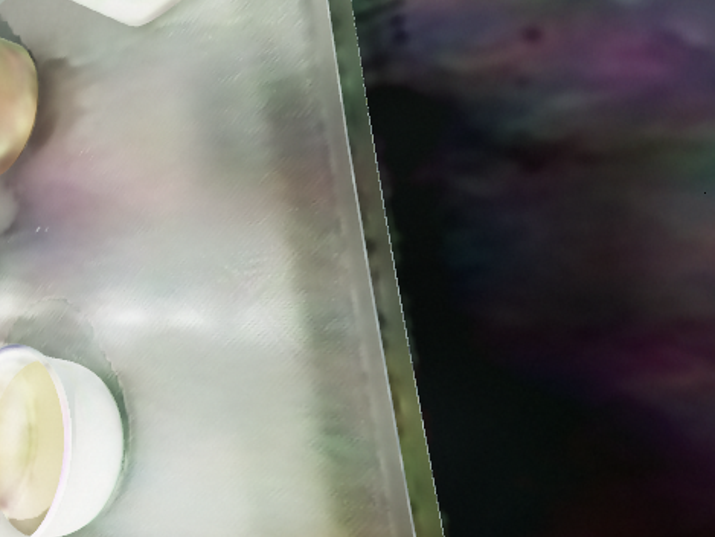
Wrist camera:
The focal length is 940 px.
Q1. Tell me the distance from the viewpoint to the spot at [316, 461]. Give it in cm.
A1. Roughly 44.3cm from the viewpoint.

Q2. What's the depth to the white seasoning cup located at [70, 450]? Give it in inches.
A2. About 18.5in from the camera.

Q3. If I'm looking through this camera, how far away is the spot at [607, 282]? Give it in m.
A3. That's 0.359m.

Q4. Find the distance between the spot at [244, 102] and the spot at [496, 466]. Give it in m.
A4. Close to 0.245m.

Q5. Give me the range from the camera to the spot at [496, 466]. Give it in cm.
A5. The depth is 37.3cm.

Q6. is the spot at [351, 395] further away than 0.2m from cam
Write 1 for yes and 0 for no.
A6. 1

